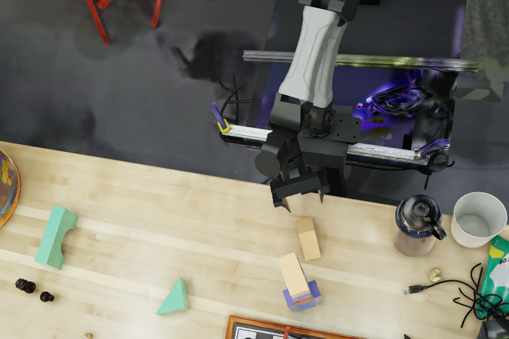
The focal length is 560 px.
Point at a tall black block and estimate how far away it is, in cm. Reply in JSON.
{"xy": [498, 338], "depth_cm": 99.6}
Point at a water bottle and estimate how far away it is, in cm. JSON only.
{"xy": [420, 244], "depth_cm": 114.4}
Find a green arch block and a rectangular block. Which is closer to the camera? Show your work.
Green arch block: pixel (57, 225), depth ≈ 143.3 cm
Rectangular block: pixel (309, 230), depth ≈ 128.8 cm
Depths: 128.8 < 143.3
Answer: rectangular block
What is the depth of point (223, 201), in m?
1.42
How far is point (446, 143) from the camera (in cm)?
136.0
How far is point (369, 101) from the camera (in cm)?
150.1
